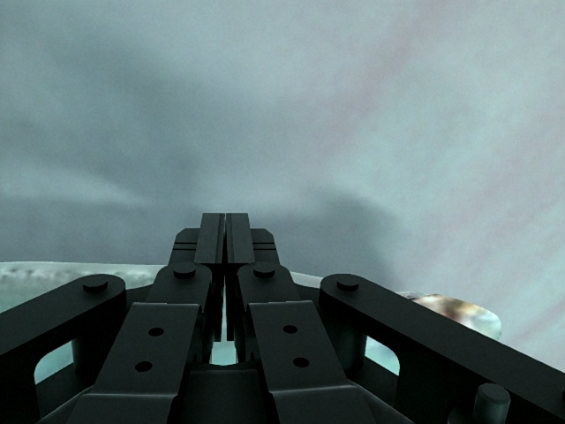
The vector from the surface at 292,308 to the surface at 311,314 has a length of 0.4 cm.
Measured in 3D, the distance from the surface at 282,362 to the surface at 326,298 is 3.3 cm.
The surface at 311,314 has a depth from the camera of 9.3 cm.
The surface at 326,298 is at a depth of 11.1 cm.
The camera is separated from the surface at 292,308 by 9.4 cm.
